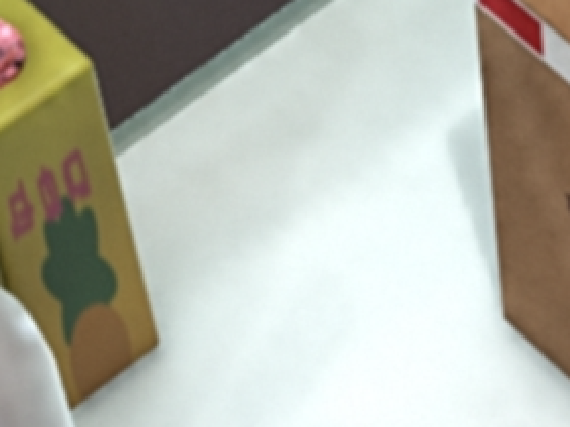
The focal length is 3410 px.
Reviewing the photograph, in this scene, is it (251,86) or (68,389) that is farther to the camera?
(251,86)

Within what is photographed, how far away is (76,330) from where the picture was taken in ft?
5.422

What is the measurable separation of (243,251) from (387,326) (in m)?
0.089

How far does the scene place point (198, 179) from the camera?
5.816ft

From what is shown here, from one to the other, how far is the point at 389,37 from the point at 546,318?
0.228 m

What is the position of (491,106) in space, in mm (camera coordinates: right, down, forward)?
(94, -49, 1548)

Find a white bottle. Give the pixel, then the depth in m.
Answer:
[11,399], 1.495 m

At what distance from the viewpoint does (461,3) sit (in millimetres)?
1822

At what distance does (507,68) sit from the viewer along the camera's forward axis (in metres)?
1.506

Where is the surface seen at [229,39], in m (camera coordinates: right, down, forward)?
(-0.029, -0.091, 1.781)

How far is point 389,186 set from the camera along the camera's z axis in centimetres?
175.8

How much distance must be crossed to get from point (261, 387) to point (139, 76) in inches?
6.95

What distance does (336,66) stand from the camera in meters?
1.806

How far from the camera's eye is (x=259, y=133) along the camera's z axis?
178.6cm

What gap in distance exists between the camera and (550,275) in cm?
161.4

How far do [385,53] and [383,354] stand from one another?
18.9 cm
